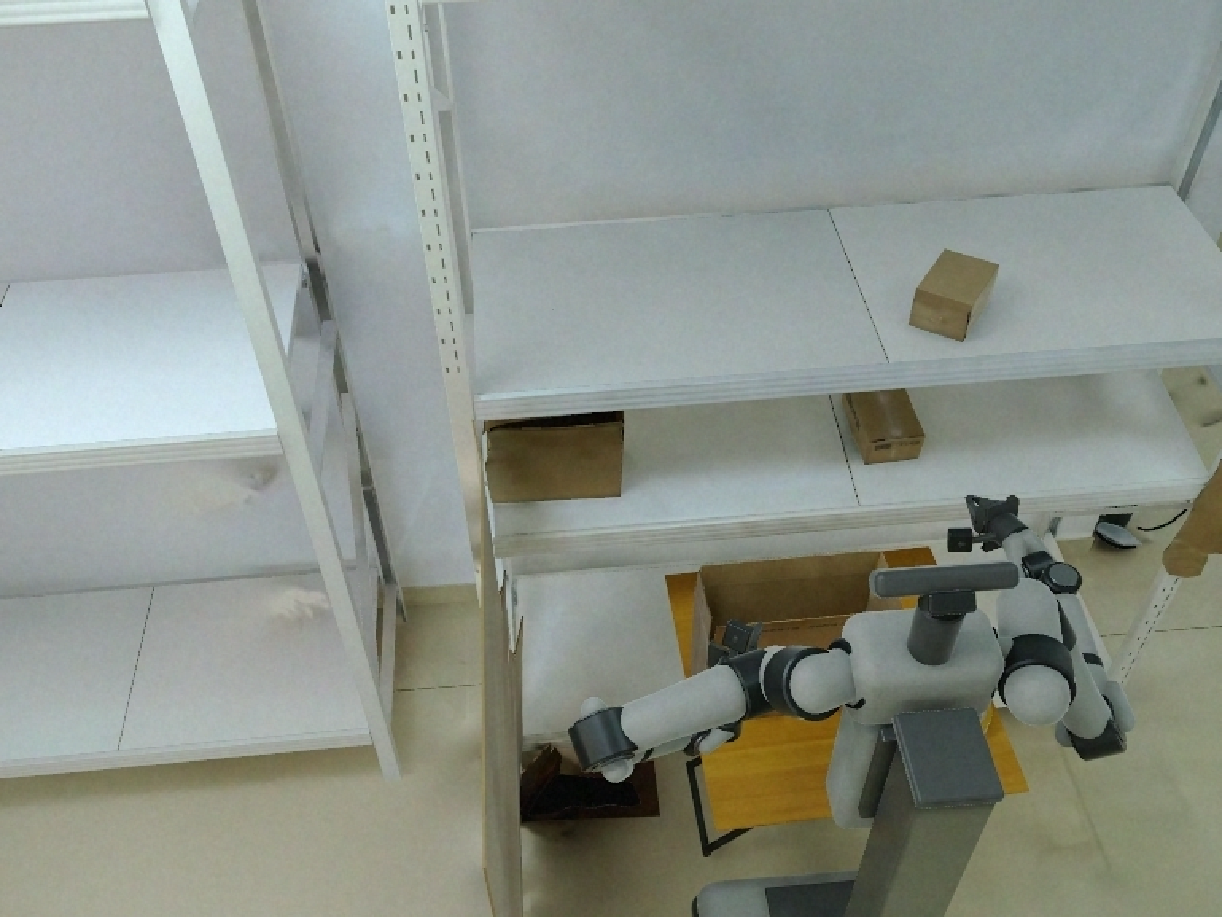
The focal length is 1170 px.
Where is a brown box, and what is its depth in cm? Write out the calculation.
Position in the image: (957, 285)
Edges: (939, 335), (966, 255)
Span in pixels = √((966 − 939)² + (335 − 255)²) = 84 px
Physical span ≈ 15.5 cm
Distance from the camera = focal length × physical span ÷ span in pixels = 1170 × 15.5 ÷ 84 = 215.9 cm
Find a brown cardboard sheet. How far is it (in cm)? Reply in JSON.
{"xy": [505, 892], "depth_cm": 173.2}
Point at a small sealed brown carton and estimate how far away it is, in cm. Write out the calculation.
Position in the image: (891, 425)
Edges: (852, 434), (916, 414)
Span in pixels = √((916 − 852)² + (434 − 414)²) = 67 px
Physical span ≈ 13.0 cm
Distance from the camera = focal length × physical span ÷ span in pixels = 1170 × 13.0 ÷ 67 = 227.0 cm
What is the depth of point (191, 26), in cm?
149.0
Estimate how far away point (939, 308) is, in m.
2.014
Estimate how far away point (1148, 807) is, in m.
2.745
